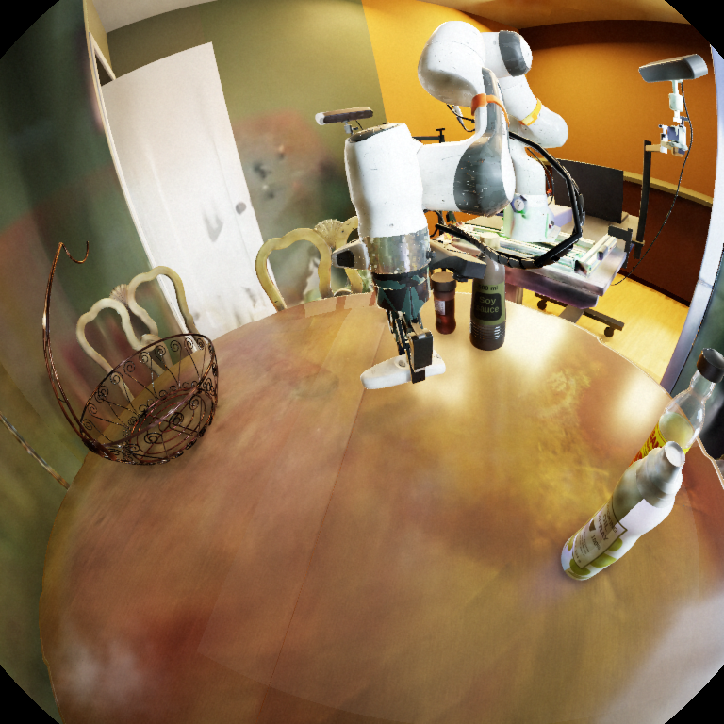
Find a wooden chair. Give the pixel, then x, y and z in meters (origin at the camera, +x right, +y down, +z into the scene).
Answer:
[336, 233], at (-0.076, -0.377, 0.901)

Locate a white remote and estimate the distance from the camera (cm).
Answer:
[388,372], 48.5 cm

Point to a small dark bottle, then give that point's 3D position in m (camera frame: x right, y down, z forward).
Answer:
(441, 324), at (0.156, -0.073, 0.620)

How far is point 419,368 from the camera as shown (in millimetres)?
434

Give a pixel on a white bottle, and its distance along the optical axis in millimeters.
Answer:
(647, 493), 148 millimeters

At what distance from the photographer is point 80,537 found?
35.7cm

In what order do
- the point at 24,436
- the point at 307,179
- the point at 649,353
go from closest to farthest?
the point at 24,436, the point at 649,353, the point at 307,179

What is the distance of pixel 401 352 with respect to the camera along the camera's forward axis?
516 mm

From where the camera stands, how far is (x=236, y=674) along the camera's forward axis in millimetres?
216

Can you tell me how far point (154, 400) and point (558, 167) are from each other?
0.852m

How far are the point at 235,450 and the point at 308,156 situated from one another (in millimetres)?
2054

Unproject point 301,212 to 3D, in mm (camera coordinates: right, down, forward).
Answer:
(-417, -1025, 2046)

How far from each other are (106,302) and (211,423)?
819 mm

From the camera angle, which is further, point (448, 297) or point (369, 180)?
point (448, 297)

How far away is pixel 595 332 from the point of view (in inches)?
65.27

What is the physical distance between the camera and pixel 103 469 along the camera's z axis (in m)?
0.482

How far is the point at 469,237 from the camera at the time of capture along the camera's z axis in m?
0.386

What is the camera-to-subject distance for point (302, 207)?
2032 mm

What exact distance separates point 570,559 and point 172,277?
1.366 meters

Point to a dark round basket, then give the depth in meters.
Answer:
[97, 445], 0.346 meters

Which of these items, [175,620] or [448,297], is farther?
[448,297]

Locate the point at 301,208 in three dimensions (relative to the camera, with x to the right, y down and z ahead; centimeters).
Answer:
(-41.6, -104.8, 203.2)
